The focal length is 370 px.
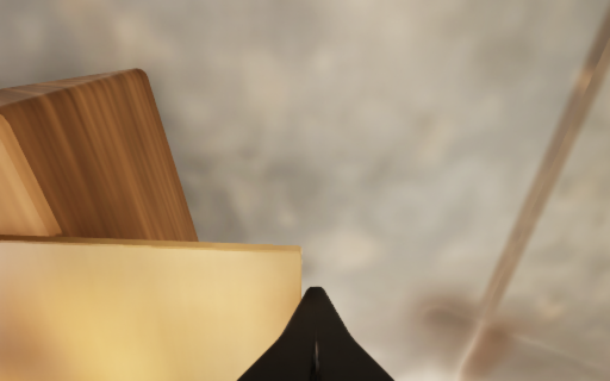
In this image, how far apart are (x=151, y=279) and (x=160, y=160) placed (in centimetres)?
7.6

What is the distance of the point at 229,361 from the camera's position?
0.362 feet

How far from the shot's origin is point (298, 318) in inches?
3.41

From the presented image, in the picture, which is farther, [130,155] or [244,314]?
[130,155]

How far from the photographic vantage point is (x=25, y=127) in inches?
3.55

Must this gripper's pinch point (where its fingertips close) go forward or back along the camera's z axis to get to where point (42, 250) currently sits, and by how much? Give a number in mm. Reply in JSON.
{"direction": "back", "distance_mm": 20}

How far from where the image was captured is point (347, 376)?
62mm

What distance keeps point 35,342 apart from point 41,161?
5.5cm

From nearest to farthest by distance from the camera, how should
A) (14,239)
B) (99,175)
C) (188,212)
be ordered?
(14,239), (99,175), (188,212)

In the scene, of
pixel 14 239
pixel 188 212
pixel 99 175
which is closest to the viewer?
pixel 14 239

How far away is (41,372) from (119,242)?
58 mm

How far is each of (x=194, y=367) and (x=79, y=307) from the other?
3.7 cm

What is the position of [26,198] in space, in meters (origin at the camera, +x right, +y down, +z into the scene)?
(-0.069, 0.002, 0.092)

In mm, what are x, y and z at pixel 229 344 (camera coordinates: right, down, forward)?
(-22, 45, 107)

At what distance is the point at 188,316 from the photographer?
103 millimetres

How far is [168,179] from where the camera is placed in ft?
0.546

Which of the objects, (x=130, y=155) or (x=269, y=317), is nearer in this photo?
(x=269, y=317)

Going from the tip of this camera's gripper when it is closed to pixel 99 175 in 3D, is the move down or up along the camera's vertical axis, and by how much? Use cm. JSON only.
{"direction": "up", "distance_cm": 4.0}

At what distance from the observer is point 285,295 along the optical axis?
0.099 m

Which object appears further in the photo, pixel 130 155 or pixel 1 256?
pixel 130 155

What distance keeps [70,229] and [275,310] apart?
6.1 centimetres

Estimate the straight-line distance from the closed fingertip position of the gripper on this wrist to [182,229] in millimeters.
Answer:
88

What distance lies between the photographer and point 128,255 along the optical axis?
0.310 feet

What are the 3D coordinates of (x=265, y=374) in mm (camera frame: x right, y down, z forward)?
(-7, 32, 63)

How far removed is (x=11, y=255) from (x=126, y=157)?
0.050 meters

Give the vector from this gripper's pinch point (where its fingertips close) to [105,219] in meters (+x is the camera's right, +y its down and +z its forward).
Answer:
(-0.067, -0.026, 0.003)

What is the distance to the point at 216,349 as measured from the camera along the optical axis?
108 mm
